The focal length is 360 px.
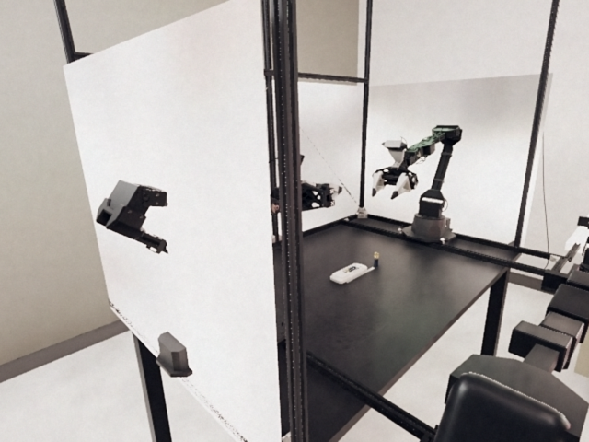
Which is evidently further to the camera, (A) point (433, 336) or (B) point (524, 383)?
(A) point (433, 336)

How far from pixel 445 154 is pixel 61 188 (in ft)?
6.037

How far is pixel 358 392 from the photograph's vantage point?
0.656 metres

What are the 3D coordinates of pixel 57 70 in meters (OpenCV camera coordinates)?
(-1.119, -0.713, 1.737)

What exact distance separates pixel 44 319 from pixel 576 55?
3362mm

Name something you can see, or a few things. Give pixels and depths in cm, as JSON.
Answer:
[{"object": "white remote controller", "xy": [342, 274], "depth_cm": 112.6}]

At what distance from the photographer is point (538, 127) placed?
117.1 centimetres

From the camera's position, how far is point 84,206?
1927 mm

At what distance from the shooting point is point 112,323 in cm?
213.8

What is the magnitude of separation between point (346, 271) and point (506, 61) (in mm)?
2136

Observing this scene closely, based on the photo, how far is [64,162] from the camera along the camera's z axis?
6.004ft

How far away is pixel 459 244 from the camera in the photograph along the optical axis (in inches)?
55.16

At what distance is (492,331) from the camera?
54.56 inches

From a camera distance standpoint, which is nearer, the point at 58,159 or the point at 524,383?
the point at 524,383

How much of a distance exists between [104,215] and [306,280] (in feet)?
2.205

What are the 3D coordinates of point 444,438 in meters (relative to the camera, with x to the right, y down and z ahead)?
(0.111, 0.161, 0.258)

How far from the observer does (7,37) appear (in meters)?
1.598
